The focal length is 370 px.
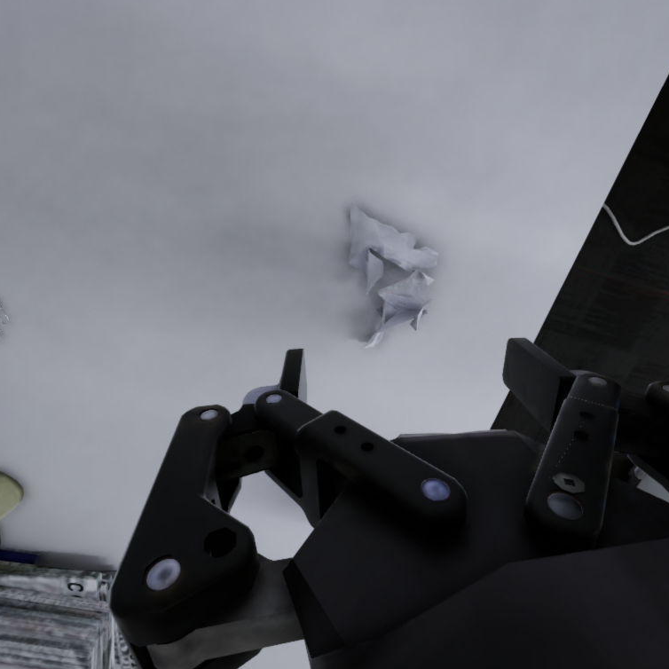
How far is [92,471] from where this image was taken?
35.0 cm

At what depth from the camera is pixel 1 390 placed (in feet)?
1.045

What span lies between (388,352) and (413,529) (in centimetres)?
24.0

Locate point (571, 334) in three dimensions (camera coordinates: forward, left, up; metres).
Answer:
(1.217, -0.786, -0.002)

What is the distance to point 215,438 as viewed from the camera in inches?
3.83

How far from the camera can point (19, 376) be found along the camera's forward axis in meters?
0.314

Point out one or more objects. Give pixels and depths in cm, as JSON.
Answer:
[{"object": "stacked magazine", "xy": [81, 634], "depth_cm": 34.4}, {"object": "crumpled white paper", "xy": [405, 253], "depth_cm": 25.8}]

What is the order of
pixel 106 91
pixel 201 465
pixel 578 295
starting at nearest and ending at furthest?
1. pixel 201 465
2. pixel 106 91
3. pixel 578 295

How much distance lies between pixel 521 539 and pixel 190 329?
28.0 cm

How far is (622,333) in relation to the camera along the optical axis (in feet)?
3.989

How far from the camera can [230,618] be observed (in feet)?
0.209

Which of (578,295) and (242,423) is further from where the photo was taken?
(578,295)

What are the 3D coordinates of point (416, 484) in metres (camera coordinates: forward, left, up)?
(0.072, -0.016, -0.029)

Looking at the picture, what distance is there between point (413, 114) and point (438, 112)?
0.056ft

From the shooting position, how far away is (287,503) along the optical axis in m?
0.366

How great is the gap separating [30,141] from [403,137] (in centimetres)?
25.0

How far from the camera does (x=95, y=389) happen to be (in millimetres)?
319

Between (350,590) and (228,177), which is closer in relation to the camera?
(350,590)
